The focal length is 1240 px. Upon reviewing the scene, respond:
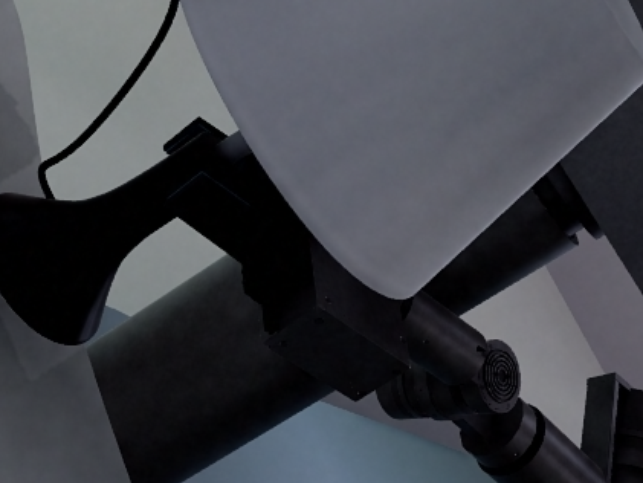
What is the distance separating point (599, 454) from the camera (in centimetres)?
102.1

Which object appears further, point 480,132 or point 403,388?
point 403,388

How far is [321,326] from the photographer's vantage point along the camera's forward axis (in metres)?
0.692

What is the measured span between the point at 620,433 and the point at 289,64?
0.598m

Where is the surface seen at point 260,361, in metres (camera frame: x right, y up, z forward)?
(-0.052, -0.102, 1.053)

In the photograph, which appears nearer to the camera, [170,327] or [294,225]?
[294,225]

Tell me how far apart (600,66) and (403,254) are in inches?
5.12

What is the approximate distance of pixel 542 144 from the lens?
23.52 inches

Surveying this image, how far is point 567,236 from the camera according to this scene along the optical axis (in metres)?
1.014

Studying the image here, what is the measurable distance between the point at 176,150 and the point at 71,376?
171 millimetres

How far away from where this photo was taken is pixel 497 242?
1000 millimetres

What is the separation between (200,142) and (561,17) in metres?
0.221

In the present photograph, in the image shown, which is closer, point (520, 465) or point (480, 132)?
point (480, 132)

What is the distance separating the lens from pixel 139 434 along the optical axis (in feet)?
3.569

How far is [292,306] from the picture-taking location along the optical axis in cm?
69.4

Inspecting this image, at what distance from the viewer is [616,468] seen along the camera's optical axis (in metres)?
1.023

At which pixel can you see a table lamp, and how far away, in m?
[393, 28], 0.560 m

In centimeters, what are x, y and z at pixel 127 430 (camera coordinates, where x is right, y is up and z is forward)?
(-17.0, -16.6, 108.9)
